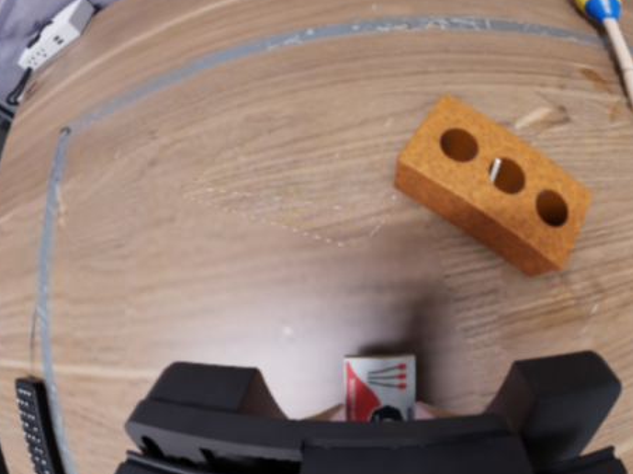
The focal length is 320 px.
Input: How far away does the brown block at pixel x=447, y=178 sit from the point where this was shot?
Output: 140 mm
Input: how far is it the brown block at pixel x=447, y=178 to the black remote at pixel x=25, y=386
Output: 385 mm
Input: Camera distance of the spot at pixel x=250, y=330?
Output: 180 mm
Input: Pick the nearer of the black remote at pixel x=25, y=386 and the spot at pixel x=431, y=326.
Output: The spot at pixel x=431, y=326
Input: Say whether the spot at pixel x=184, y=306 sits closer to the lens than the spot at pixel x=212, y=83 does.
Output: Yes
